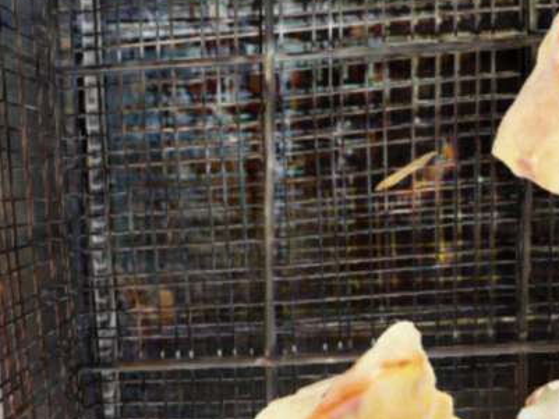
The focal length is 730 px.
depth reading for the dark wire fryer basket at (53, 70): 26.3 centimetres
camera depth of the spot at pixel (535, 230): 28.7 centimetres
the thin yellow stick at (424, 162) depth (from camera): 26.8 centimetres
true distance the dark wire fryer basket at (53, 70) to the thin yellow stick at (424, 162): 13.7 centimetres
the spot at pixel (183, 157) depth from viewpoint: 28.8 centimetres
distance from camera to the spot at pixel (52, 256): 25.6 centimetres
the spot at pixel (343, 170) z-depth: 27.8 centimetres
